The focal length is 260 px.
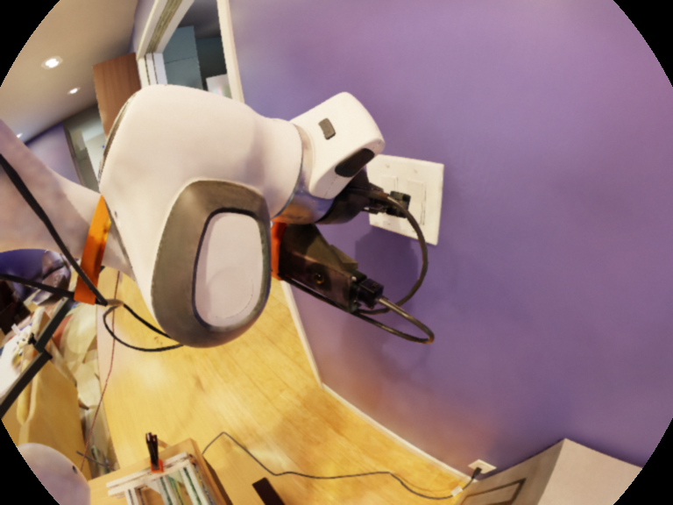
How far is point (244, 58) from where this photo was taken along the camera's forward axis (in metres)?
0.446

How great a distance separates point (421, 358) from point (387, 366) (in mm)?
156

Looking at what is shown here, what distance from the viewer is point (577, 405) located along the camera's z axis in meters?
0.269

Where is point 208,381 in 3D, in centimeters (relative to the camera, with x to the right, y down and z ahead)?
(-80.6, 81.2, 134.4)

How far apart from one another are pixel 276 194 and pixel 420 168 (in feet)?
0.749

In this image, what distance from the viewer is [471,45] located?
7.65 inches

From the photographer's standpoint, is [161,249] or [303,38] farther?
[303,38]

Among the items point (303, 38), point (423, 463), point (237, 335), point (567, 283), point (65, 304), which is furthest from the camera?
point (423, 463)

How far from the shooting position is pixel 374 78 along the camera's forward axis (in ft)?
0.987

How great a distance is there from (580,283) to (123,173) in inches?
17.77

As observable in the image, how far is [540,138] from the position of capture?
0.199m

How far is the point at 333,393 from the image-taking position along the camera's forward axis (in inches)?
46.99

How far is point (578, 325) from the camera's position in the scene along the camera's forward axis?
24.3 centimetres

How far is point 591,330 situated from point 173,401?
6.193 feet

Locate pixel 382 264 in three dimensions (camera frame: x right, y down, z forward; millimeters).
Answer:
(87, 22, 484)

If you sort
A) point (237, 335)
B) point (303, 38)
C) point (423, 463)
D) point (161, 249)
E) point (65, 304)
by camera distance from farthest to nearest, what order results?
1. point (423, 463)
2. point (65, 304)
3. point (303, 38)
4. point (237, 335)
5. point (161, 249)

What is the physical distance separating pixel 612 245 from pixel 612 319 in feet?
0.373

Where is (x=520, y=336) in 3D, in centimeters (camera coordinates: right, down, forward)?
(29.6, 13.5, 32.8)

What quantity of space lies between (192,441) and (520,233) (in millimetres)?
789

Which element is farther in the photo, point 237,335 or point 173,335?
point 237,335

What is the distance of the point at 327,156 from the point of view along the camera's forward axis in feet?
0.596

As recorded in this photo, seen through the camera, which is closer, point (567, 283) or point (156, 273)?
point (156, 273)

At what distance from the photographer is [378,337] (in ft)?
2.045
